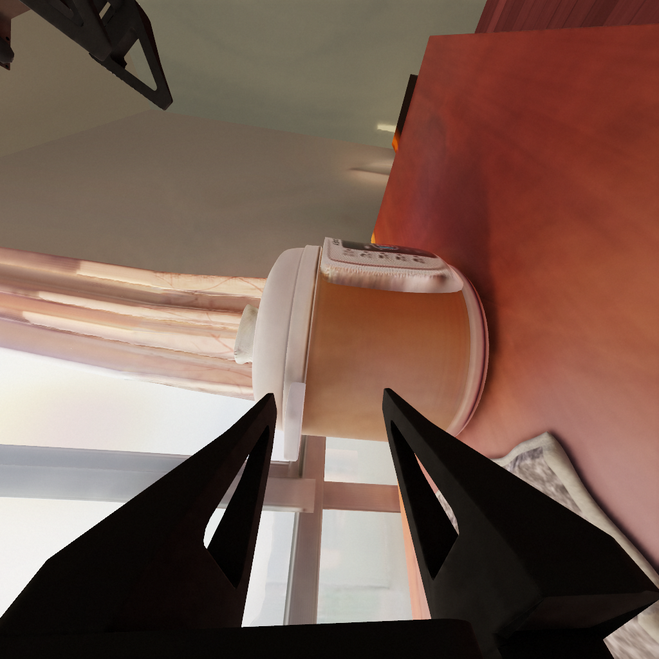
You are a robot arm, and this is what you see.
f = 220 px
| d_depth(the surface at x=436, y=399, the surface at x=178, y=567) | 18.0 cm |
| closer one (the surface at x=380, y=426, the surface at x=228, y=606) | the surface at x=228, y=606 |
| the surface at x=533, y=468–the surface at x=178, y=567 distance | 23.0 cm |
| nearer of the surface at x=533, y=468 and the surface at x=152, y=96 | the surface at x=533, y=468 |
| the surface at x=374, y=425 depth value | 24.1 cm |
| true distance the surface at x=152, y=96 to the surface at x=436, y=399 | 43.0 cm |
